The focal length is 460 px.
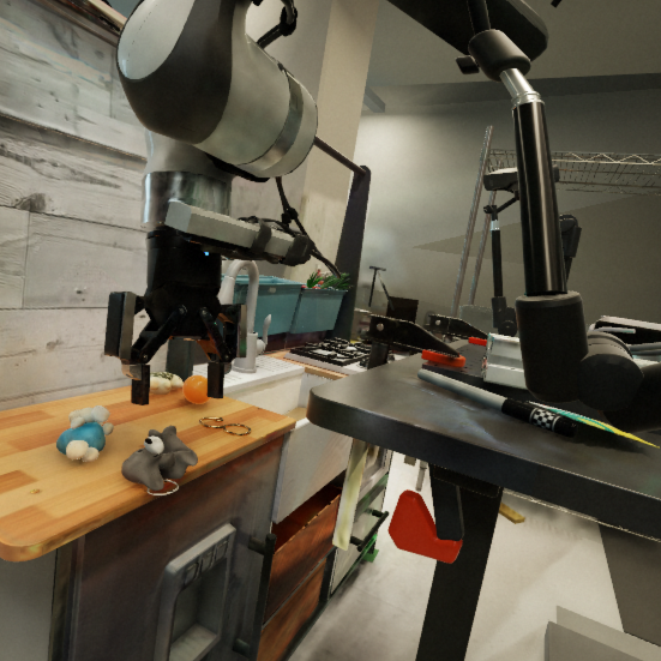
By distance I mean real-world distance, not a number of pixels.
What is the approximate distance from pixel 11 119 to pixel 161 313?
0.274 metres

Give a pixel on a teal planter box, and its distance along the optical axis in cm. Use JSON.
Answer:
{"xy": [308, 319], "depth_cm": 117.6}

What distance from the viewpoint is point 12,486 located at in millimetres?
379

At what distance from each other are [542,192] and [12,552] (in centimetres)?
39.3

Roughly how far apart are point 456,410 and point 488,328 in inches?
57.66

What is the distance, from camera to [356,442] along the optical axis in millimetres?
499

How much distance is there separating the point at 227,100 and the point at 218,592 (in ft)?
1.823

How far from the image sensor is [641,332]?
2.050 feet

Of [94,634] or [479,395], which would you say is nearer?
[479,395]

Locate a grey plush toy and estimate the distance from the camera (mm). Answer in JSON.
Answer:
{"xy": [162, 450], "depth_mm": 422}

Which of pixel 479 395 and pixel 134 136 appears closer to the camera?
pixel 479 395

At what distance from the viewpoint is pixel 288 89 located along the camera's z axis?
389 mm

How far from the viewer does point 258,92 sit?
35.7cm

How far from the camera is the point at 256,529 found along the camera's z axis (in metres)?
0.640

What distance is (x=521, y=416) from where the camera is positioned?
33.5 cm

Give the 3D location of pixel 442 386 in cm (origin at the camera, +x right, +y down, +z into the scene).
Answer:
(9.4, 4.8, 39.2)

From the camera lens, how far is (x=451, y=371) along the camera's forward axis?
0.432 metres

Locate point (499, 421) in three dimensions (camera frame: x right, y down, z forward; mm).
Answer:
(120, 65, 329)

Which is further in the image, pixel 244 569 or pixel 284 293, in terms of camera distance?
pixel 284 293
